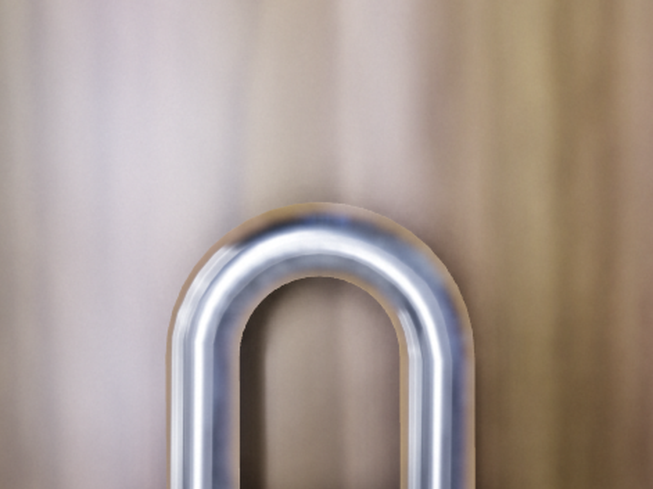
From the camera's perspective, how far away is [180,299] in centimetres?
10.1

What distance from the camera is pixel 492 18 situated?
116mm

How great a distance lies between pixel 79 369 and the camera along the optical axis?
0.115 m

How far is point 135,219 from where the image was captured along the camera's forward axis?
115 mm

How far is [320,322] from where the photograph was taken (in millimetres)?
116

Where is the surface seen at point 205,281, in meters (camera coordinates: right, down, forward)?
(-0.013, 0.004, 0.099)

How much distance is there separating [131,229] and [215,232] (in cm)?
1.0

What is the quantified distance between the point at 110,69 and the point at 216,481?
5.1cm

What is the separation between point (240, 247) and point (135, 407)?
0.029 m

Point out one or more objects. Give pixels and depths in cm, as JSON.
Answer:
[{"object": "padlock", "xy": [422, 326], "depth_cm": 10.0}]

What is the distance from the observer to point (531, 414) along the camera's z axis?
116 mm

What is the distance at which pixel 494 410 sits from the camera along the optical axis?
11.6 cm

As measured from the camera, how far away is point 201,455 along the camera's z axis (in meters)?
0.099

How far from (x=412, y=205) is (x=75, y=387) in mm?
46

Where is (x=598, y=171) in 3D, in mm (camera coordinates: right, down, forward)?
(33, -9, 116)
